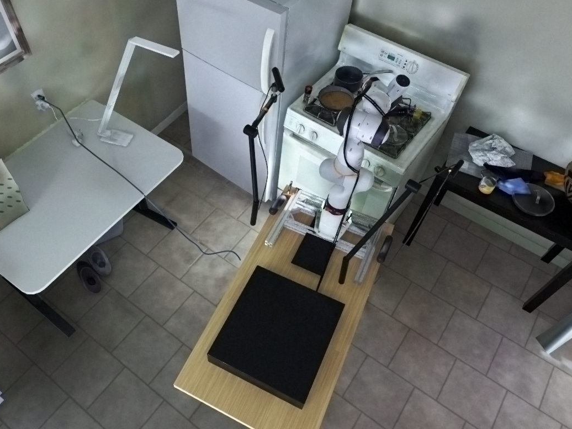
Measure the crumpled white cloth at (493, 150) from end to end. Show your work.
Actual size ~ 27.2 cm
Endpoints: (468, 149), (514, 151)
Apparent size = sqrt((514 - 468)**2 + (151 - 149)**2) = 46 px
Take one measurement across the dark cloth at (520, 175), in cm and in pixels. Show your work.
Actual size ~ 30.9 cm
Endpoints: (490, 171), (543, 178)
Apparent size = sqrt((543 - 490)**2 + (178 - 171)**2) = 53 px
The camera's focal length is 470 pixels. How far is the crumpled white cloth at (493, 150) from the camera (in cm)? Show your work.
Distance = focal length * actual size / apparent size = 470 * 27.2 / 46 = 277.9 cm
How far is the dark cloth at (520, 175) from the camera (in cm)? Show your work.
Distance = focal length * actual size / apparent size = 470 * 30.9 / 53 = 274.0 cm
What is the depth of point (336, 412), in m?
2.617
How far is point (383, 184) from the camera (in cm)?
257.3
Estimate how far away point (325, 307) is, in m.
2.097
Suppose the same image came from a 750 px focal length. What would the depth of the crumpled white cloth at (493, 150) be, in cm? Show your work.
Distance = focal length * actual size / apparent size = 750 * 27.2 / 46 = 443.5 cm
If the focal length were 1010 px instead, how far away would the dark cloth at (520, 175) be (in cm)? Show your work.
Distance = focal length * actual size / apparent size = 1010 * 30.9 / 53 = 588.8 cm
